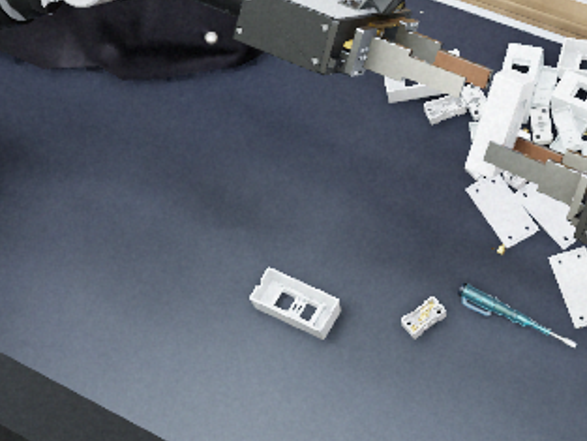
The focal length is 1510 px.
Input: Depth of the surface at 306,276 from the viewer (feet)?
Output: 4.8ft.
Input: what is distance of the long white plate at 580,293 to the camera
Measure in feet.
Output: 4.6ft.
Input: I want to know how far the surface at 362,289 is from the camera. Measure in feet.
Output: 4.7ft.
